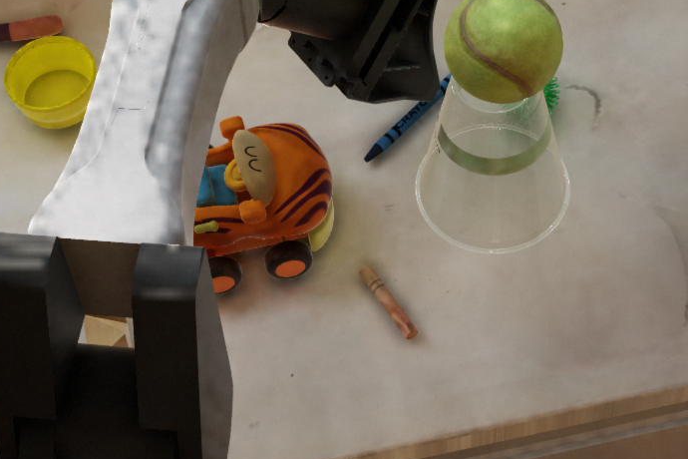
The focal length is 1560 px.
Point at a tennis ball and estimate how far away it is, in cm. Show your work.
Position in the image: (522, 38)
Edge pixels: (443, 43), (563, 43)
Span in pixels = 563 − 443 = 120 px
Actual span ≈ 6.4 cm
Distance from the camera = focal length × actual span / span in pixels = 1560 × 6.4 / 120 = 83.2 cm
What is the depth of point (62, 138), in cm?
101.1
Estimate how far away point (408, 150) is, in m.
0.983
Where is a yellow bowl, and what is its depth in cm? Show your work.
Position in the image: (53, 99)
Edge pixels: (35, 123), (62, 35)
Span in pixels = √((62 − 35)² + (123 − 35)²) = 92 px
Actual span ≈ 6.0 cm
Distance from the camera = focal length × actual span / span in pixels = 1560 × 6.0 / 92 = 101.7 cm
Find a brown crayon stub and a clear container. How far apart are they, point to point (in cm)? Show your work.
Brown crayon stub: pixel (405, 323), depth ≈ 90.8 cm
Clear container: pixel (503, 205), depth ≈ 90.8 cm
Difference across the image ≈ 9.0 cm
Depth difference = 90.8 − 90.8 = 0.0 cm
Straight-line distance = √(difference across the image² + depth difference²) = √(9.0² + 0.0²) = 9.0 cm
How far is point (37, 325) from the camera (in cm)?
62.1
